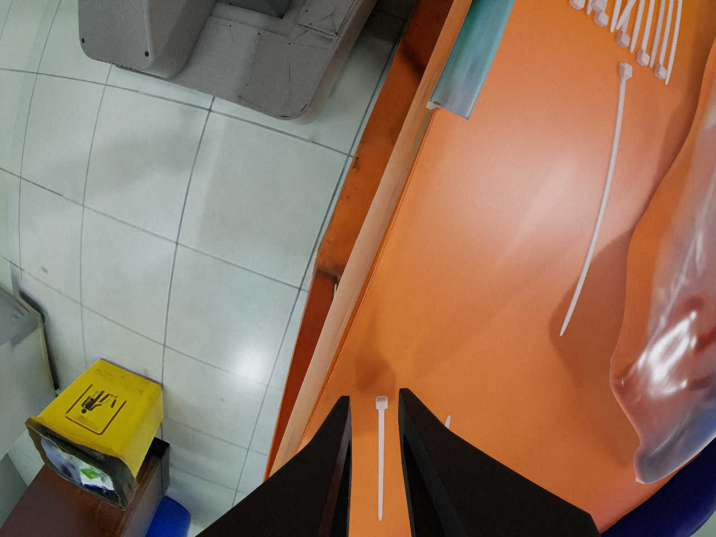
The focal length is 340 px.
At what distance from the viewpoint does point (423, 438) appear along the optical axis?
2.63 inches

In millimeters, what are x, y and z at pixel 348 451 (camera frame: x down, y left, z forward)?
(56, 3, 93)

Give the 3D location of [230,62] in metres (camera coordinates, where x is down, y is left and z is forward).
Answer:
(-0.393, 0.243, 0.534)

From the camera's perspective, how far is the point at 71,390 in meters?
0.861

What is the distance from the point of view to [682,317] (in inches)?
2.80

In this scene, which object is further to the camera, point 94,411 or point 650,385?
point 94,411

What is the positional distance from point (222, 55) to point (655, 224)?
695mm

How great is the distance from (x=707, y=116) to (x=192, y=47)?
0.737 metres

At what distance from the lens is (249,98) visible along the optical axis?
1.844ft

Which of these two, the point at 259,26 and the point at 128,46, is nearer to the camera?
the point at 128,46

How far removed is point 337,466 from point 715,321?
0.124 meters

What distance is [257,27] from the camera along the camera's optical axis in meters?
0.512

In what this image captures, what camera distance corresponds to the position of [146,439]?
962 mm

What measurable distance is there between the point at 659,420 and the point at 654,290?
0.158 ft

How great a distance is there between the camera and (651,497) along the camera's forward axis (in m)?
0.179

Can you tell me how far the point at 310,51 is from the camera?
1.751ft
